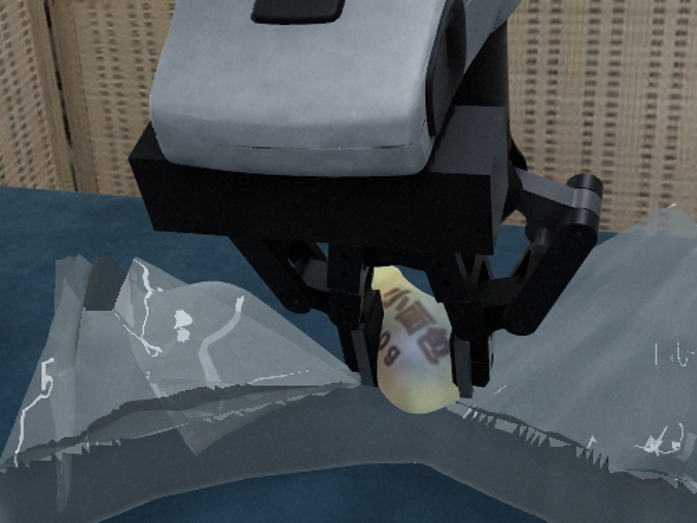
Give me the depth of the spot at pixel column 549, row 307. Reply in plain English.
The camera is 34 centimeters from the spot at pixel column 549, row 307.
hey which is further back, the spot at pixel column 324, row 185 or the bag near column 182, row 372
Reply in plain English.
It's the bag near column 182, row 372.
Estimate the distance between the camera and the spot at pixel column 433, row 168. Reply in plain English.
Roughly 23 centimeters.
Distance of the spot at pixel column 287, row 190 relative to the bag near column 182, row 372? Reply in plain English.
Around 32 centimeters, point to point.
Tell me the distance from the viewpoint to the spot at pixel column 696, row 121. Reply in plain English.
Its depth is about 106 centimeters.
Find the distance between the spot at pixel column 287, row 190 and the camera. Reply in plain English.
The depth is 24 centimeters.
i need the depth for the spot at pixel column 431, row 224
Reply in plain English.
Somewhere near 24 centimeters.
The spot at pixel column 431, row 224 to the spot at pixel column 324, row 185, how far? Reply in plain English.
Somewhere around 3 centimeters.
